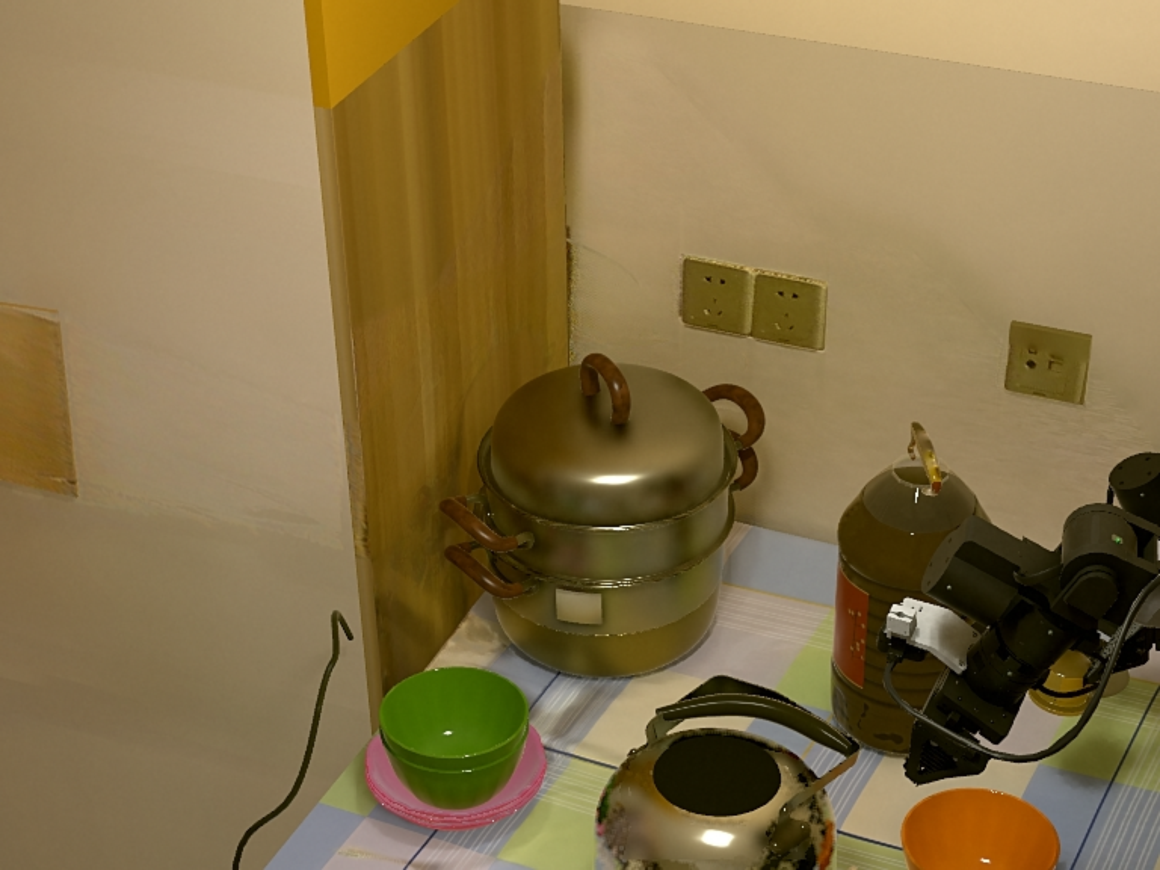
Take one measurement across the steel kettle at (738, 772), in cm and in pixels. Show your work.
Actual size ≈ 21.1 cm
Edge pixels: (613, 772), (844, 772)
Size in the image = 844 − 613 = 231 px
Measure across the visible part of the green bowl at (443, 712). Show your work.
Actual size ≈ 14.9 cm
Edge pixels: (379, 718), (528, 718)
Size in the image = 528 − 379 = 149 px
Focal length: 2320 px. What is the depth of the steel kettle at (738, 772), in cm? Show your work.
Distance = focal length × actual size ÷ size in the image = 2320 × 21.1 ÷ 231 = 211.9 cm
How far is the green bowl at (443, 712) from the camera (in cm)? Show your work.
Distance = focal length × actual size ÷ size in the image = 2320 × 14.9 ÷ 149 = 232.0 cm
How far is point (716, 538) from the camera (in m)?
2.485
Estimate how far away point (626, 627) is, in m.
2.468
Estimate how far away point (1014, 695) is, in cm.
187.6
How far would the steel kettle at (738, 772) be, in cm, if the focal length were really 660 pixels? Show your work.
Distance = focal length × actual size ÷ size in the image = 660 × 21.1 ÷ 231 = 60.3 cm
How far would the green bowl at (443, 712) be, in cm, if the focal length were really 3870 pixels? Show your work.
Distance = focal length × actual size ÷ size in the image = 3870 × 14.9 ÷ 149 = 387.0 cm
